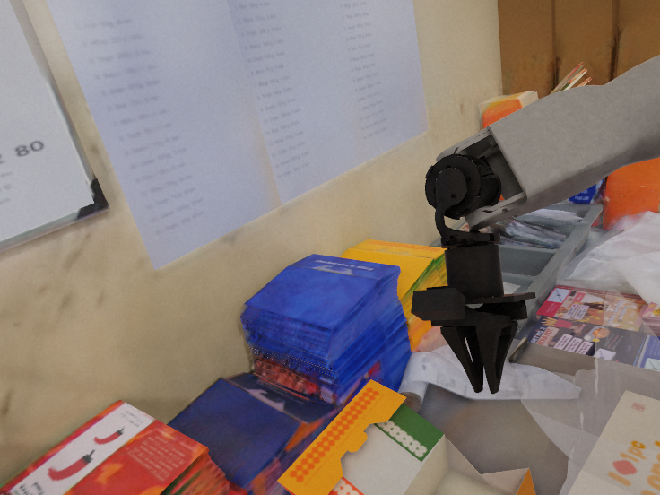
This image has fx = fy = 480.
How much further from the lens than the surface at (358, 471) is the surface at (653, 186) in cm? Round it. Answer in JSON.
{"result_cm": 56}

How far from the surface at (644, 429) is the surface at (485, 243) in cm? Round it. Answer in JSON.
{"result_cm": 26}

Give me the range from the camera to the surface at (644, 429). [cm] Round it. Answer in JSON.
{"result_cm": 50}

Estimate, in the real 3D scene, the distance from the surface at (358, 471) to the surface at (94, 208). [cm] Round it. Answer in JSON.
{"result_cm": 40}

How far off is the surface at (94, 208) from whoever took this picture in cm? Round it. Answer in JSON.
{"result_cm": 53}

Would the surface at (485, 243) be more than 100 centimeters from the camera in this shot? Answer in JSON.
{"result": false}

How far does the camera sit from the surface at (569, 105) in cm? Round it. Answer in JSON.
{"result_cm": 49}

